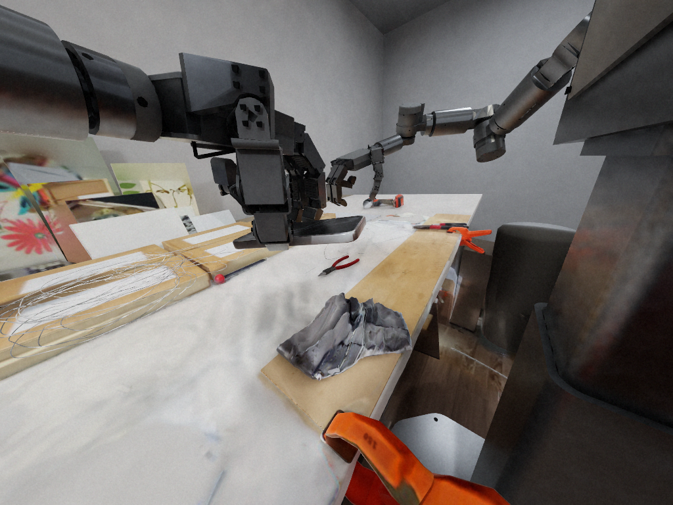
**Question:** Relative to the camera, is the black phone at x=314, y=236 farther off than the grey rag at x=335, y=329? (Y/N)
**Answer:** N

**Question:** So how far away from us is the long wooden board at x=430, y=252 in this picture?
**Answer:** ~0.562 m

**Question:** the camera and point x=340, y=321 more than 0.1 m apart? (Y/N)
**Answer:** Y

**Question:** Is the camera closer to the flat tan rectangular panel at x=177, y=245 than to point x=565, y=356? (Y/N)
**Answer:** N

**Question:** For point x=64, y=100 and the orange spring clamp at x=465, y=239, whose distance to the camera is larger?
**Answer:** the orange spring clamp at x=465, y=239

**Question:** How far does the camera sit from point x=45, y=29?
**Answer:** ~0.087 m

